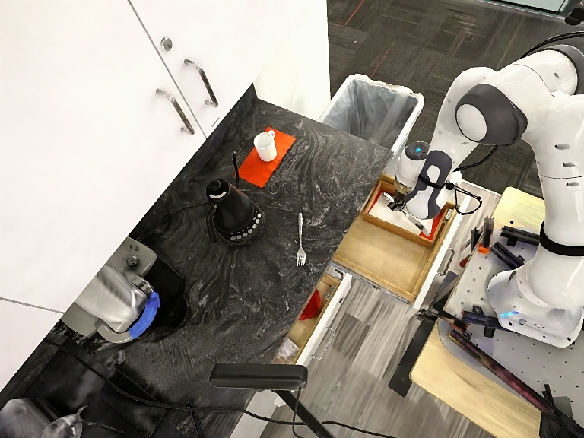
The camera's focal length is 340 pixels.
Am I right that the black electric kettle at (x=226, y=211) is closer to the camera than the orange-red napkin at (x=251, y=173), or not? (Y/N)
Y

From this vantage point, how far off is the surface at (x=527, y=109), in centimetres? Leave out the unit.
54.2

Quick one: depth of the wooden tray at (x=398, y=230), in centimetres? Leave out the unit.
121.1

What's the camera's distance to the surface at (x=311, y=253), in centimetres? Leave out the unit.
110.9

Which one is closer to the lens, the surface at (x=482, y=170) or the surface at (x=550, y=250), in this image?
surface at (x=550, y=250)

